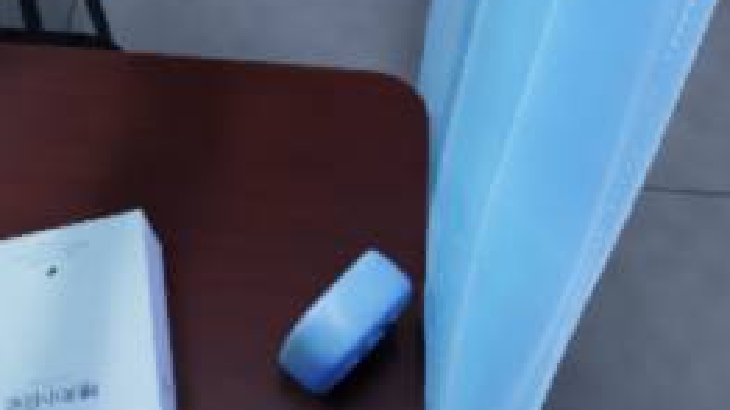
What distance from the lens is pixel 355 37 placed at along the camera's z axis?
7.400ft

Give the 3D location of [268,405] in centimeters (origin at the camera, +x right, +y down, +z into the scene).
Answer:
(-6.7, 13.9, 97.2)

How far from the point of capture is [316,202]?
3.572 ft

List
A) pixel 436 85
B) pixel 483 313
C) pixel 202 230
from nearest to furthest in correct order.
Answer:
pixel 483 313 < pixel 202 230 < pixel 436 85

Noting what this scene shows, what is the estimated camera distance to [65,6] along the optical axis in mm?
2244

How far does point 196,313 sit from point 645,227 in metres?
1.174

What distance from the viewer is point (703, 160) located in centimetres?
215.5

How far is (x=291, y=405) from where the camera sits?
974 millimetres

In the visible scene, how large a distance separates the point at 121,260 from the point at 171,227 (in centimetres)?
8.4

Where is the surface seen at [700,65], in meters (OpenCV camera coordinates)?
(0.526, -0.219, 2.281)

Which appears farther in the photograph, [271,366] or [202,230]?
[202,230]

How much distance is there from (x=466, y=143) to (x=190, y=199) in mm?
293

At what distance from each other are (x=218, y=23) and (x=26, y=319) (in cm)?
133.6

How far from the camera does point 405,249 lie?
3.504 ft

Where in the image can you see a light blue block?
(332, 327)

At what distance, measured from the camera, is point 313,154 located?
1119 millimetres

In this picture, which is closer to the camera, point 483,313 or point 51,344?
point 483,313

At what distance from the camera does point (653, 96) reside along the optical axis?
45.1 cm
